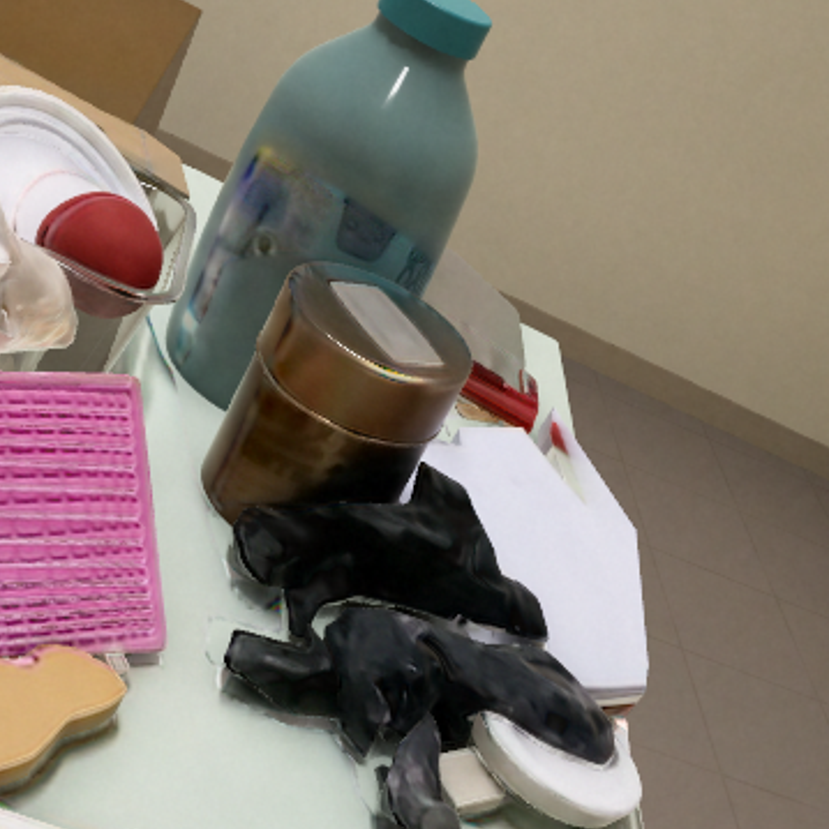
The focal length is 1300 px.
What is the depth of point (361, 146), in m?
0.54
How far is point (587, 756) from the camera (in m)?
0.49
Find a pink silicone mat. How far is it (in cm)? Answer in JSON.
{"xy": [5, 536], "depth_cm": 43.3}
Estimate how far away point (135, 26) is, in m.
1.42
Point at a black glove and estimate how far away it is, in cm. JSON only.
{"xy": [393, 569], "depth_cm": 54.6}
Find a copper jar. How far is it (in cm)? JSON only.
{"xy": [331, 465], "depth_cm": 52.5}
